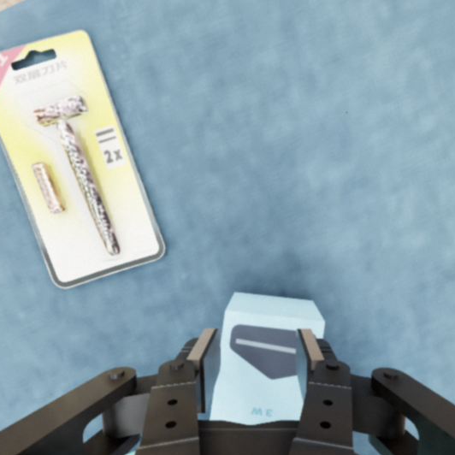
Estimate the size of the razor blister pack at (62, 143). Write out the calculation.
Physical size ≈ 19.4 cm
Edge pixels: (26, 43), (110, 274)
Size in the image = √((110 − 26)² + (274 − 43)²) = 246 px
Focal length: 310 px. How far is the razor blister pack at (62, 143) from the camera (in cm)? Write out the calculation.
Distance from the camera = focal length × physical size / size in the image = 310 × 19.4 / 246 = 24.4 cm
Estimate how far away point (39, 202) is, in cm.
26.3
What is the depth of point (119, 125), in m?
0.260
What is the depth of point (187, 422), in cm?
7.2
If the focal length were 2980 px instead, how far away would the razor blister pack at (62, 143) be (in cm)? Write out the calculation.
Distance from the camera = focal length × physical size / size in the image = 2980 × 19.4 / 246 = 235.0 cm
